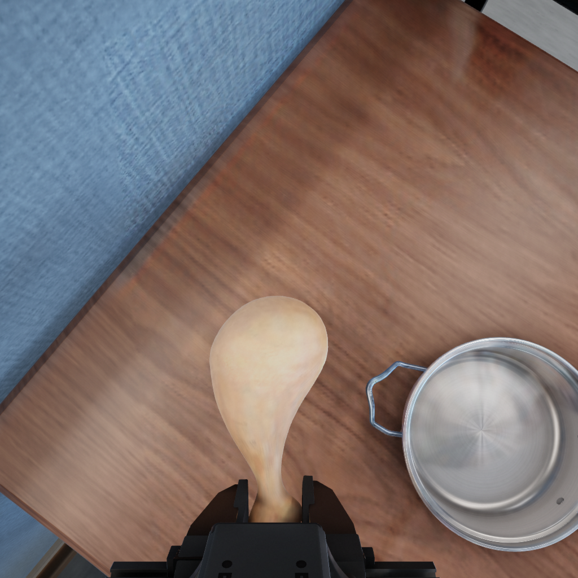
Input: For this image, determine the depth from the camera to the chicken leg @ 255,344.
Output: 16.3 cm.
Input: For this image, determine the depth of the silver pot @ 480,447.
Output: 24.0 cm.
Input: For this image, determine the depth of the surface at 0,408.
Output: 25.4 cm.
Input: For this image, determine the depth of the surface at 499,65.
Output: 27.5 cm.
